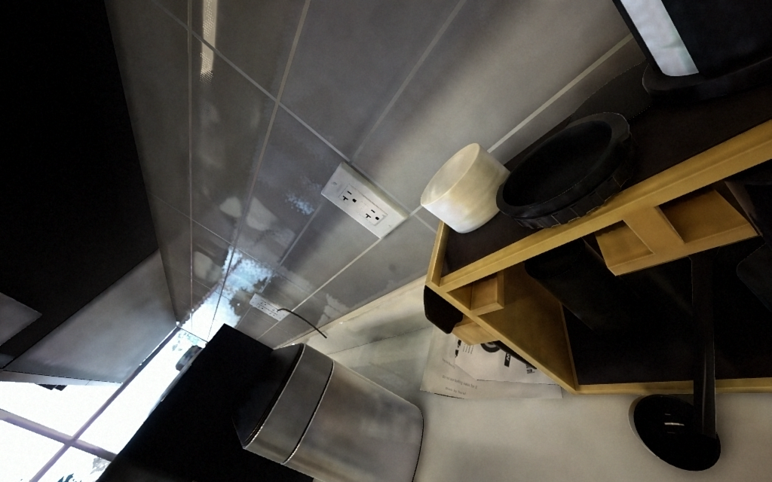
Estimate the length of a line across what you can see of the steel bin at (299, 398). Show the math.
Physical span ~ 27.9 cm
Opposite edges: (251, 382), (414, 475)
Span in pixels = sqrt((414 - 251)**2 + (475 - 382)**2) = 188 px
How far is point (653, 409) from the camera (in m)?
0.19
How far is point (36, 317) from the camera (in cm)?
44.9
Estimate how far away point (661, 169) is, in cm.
10.7
